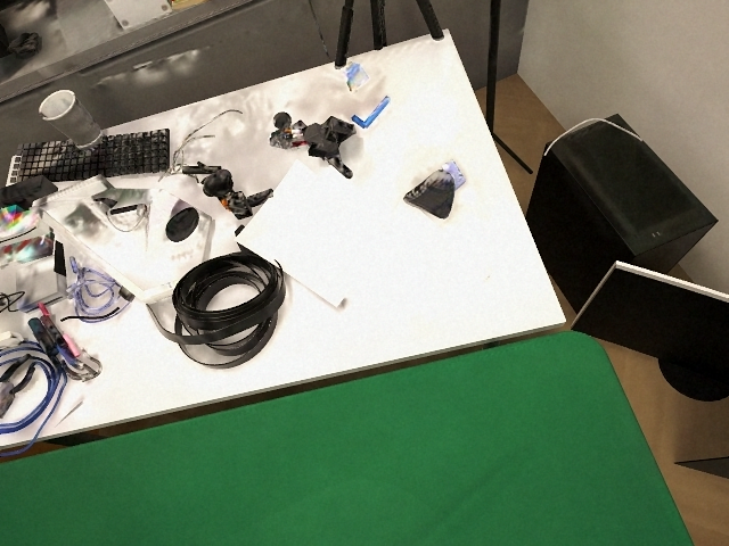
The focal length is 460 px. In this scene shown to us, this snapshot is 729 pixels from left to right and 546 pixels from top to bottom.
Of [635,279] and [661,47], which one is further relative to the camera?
[661,47]

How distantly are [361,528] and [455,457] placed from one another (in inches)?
7.01

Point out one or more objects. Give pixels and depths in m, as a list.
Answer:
- blue cable [55, 382]: 0.917 m
- black coiled strap [196, 314]: 0.832 m
- white paper sheet [314, 223]: 0.965 m
- purple cable [75, 295]: 0.977 m
- black keyboard [140, 155]: 1.135 m

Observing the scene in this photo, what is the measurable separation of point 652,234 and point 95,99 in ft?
5.320

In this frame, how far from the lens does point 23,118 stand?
4.602 feet

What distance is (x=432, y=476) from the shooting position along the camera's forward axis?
0.721m

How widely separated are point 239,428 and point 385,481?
26.6 centimetres

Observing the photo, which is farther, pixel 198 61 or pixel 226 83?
pixel 226 83

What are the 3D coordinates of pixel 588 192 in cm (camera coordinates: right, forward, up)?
(57.2, 118.3, 20.5)

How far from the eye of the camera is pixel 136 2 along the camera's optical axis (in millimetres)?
1277

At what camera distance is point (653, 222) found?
3.673 ft

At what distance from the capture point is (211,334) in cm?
82.8

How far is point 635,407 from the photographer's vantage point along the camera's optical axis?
138.8 cm

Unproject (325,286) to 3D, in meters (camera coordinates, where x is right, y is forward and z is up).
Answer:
(-0.077, 0.911, -0.026)

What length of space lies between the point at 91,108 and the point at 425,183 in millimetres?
1147

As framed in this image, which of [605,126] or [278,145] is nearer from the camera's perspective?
[278,145]

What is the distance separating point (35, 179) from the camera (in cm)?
111.2

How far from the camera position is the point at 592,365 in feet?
2.480
